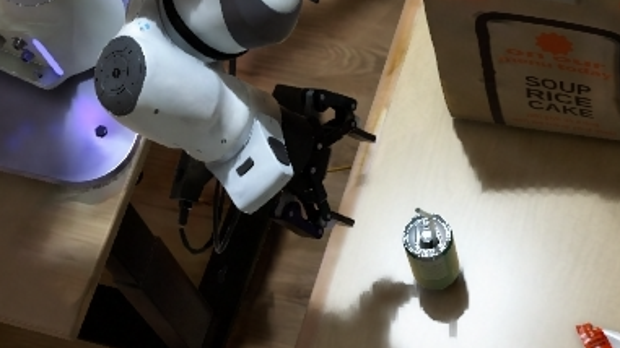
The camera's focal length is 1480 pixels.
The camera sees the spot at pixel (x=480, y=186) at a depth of 6 ft.
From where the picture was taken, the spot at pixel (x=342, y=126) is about 5 ft away.
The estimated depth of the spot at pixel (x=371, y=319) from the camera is 6 ft.
